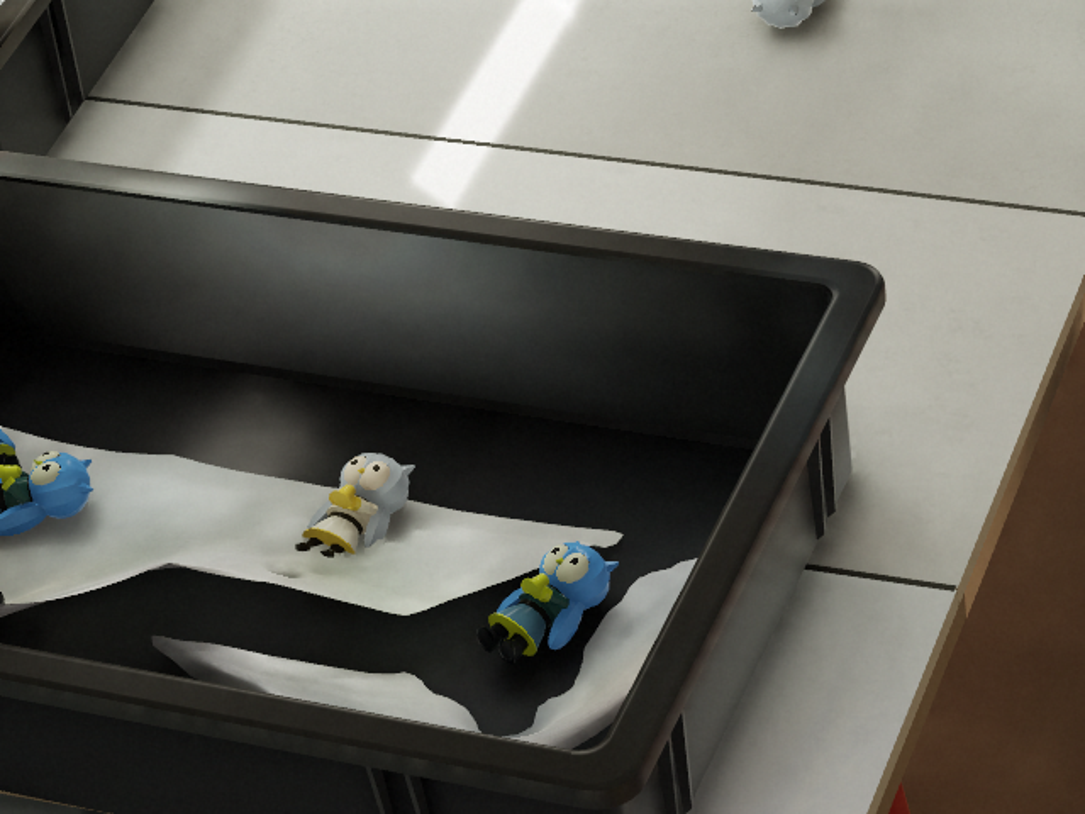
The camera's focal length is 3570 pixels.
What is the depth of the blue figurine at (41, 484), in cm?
148.8
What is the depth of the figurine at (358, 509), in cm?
149.2
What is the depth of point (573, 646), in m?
1.396
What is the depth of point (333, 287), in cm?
151.4
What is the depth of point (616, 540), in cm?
143.9
